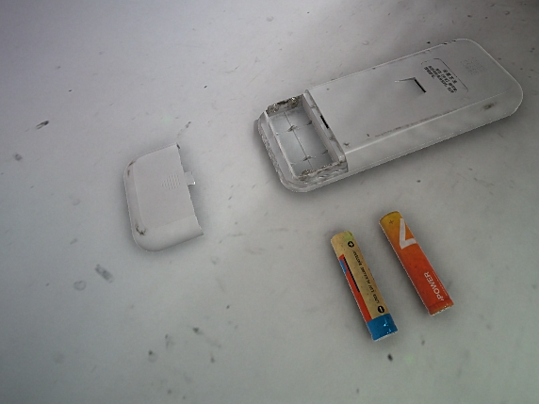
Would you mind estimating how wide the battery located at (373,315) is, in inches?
Approximately 0.4 inches.

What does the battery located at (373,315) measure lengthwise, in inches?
It's 1.7 inches long.

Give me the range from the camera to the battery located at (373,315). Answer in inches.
5.4 inches from the camera.

